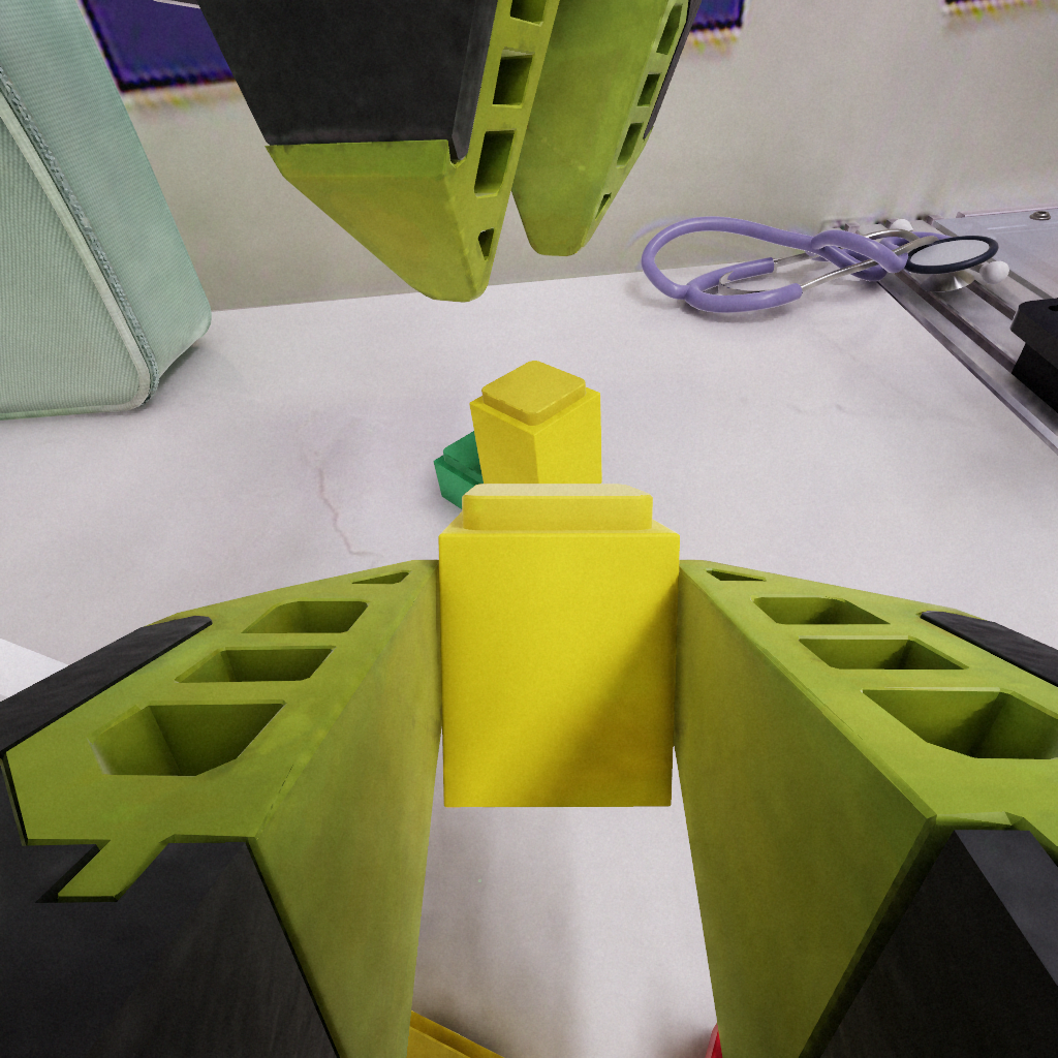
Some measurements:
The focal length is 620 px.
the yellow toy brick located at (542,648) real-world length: 4.5 cm.
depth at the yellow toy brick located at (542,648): 8.3 cm.
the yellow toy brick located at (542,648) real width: 3.2 cm.
